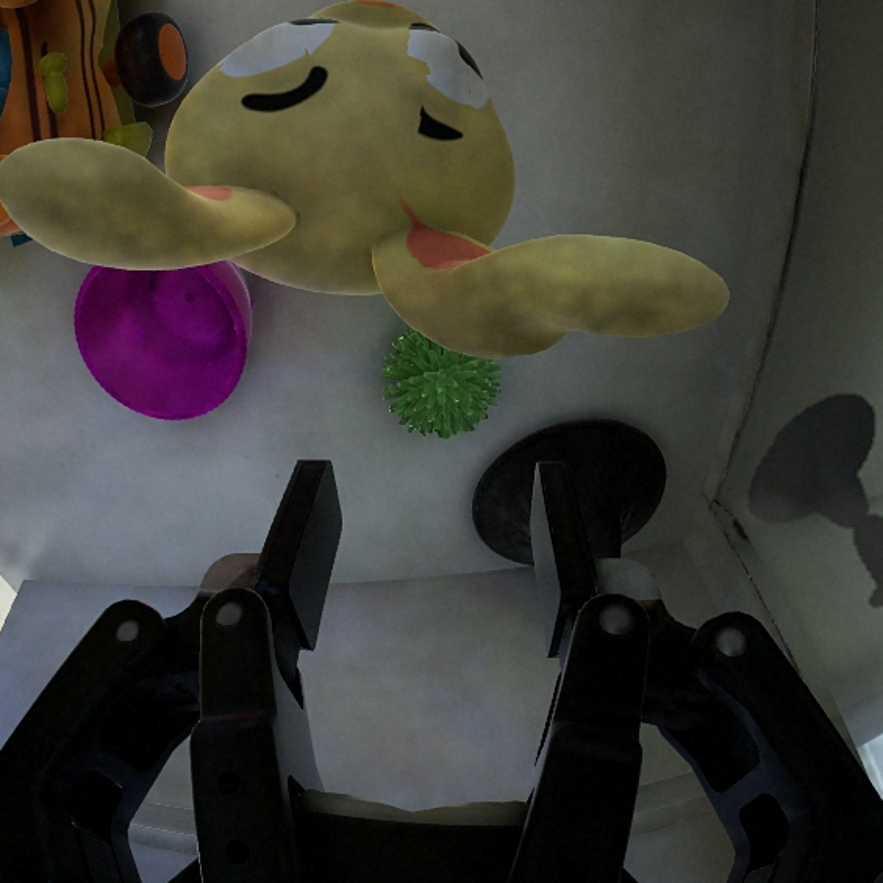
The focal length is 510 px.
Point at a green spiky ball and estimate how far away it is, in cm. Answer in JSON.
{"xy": [435, 397], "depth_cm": 15.5}
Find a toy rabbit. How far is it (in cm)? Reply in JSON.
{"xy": [302, 113], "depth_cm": 5.1}
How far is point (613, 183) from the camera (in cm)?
15.1
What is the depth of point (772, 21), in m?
0.112
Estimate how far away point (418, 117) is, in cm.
5.5
